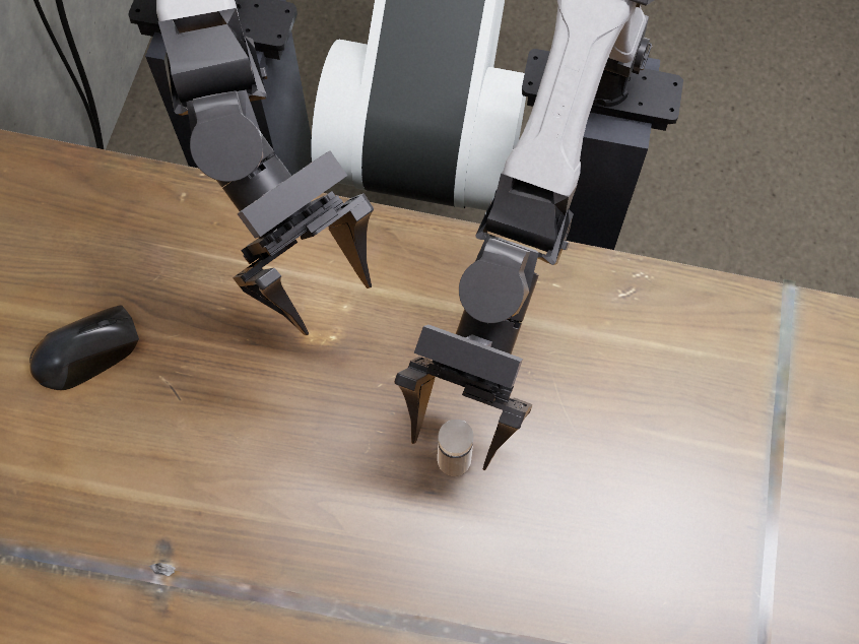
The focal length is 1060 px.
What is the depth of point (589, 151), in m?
1.35
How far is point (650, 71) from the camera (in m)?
1.35
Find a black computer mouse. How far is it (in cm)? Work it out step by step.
Position in the image: (98, 347)
Endpoints: (31, 375), (133, 324)
Apparent span = sqrt((133 - 31)^2 + (375 - 324)^2) = 114 px
Actual span ≈ 11.8 cm
Depth = focal length * actual span / apparent span = 1060 * 11.8 / 114 = 109.7 cm
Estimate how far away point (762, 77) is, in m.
2.46
